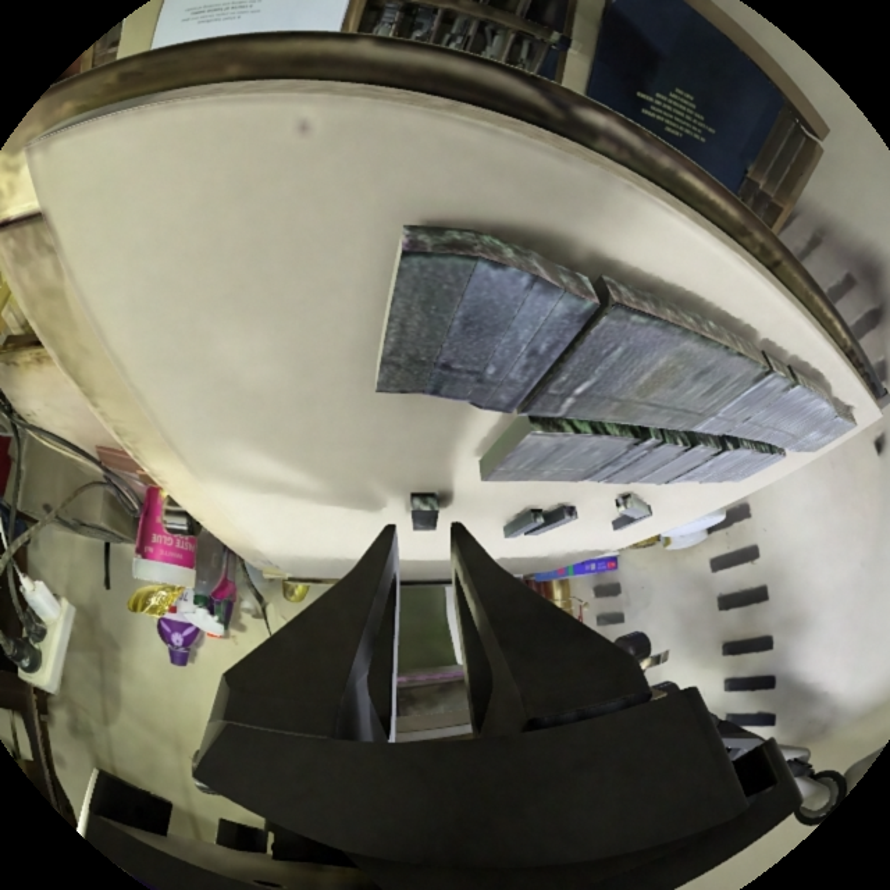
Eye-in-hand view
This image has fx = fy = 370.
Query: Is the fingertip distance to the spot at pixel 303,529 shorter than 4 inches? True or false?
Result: true
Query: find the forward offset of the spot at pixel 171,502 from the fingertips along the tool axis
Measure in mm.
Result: 102 millimetres
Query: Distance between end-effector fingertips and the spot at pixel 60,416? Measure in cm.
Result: 40.4 centimetres
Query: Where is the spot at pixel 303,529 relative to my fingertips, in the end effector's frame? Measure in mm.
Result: 49 millimetres to the left, 15 millimetres down and 22 millimetres forward
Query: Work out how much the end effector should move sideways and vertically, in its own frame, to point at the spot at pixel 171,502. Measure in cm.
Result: 19.3 centimetres to the left and 6.3 centimetres down
